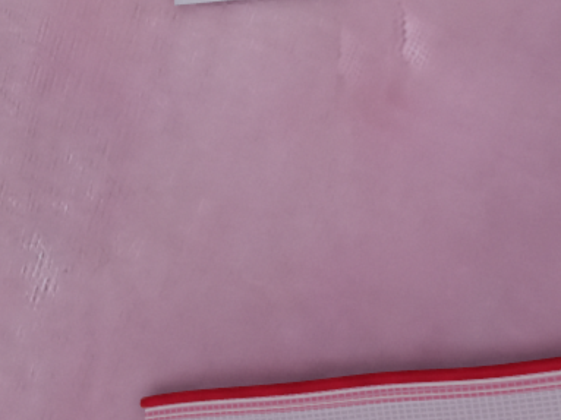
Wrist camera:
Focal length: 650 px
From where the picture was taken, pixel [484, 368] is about 299 mm away.
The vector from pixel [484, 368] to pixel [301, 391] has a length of 86 mm.
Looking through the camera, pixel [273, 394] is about 320 mm away.
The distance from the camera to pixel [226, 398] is 325 mm.
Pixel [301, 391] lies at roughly 317 mm from the camera.
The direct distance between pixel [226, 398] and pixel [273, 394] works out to 24 mm.
